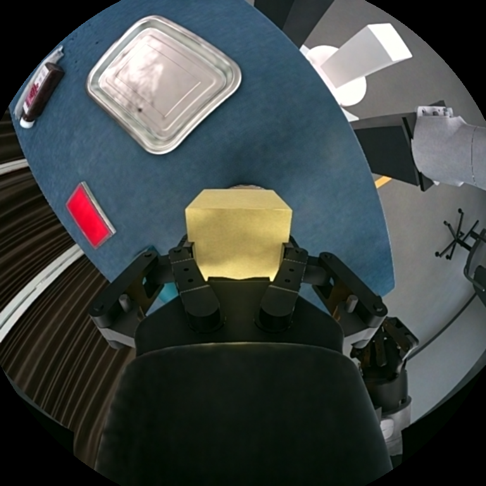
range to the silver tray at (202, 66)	18.9 centimetres
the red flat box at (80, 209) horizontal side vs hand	Left
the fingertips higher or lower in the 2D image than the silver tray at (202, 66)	Lower
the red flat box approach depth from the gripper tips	13.7 centimetres
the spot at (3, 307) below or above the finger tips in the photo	Below
